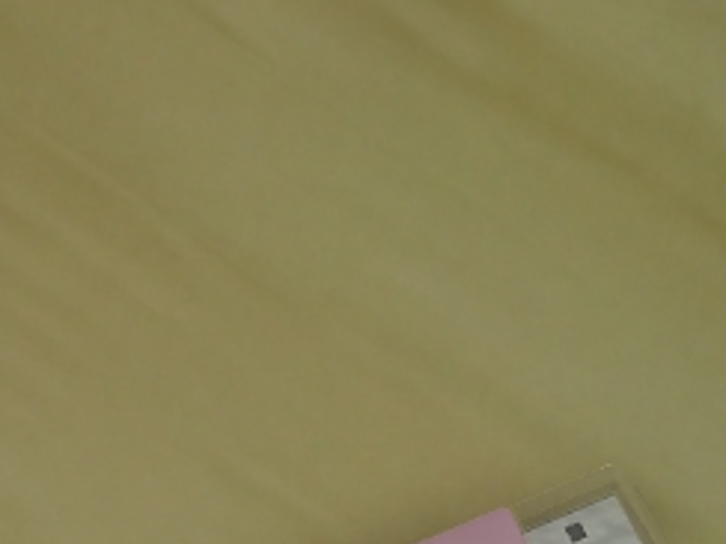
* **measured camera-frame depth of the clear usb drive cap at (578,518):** 704 millimeters.
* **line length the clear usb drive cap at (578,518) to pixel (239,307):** 54 millimeters.
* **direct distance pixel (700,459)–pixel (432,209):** 48 millimeters.
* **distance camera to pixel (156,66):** 747 millimeters.
